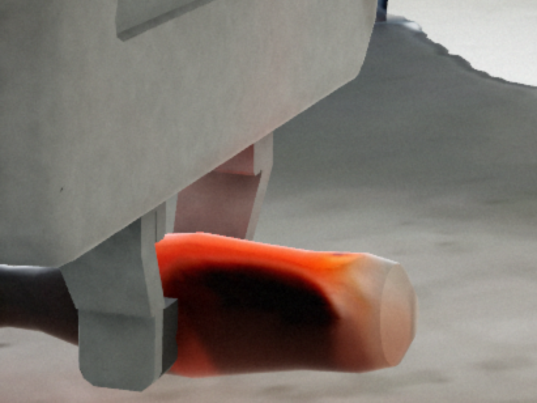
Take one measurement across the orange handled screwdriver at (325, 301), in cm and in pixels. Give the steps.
Actual size ≈ 5.3 cm
Edge pixels: (177, 306), (418, 298)
Size in the image = √((418 - 177)² + (306 - 298)²) = 241 px
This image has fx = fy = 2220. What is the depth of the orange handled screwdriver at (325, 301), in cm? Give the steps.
Distance from the camera = focal length · actual size / size in the image = 2220 · 5.3 / 241 = 48.8 cm
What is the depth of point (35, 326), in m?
0.518
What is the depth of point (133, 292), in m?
0.473
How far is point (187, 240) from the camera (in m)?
0.502
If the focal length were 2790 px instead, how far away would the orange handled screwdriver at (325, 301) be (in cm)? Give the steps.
Distance from the camera = focal length · actual size / size in the image = 2790 · 5.3 / 241 = 61.4 cm
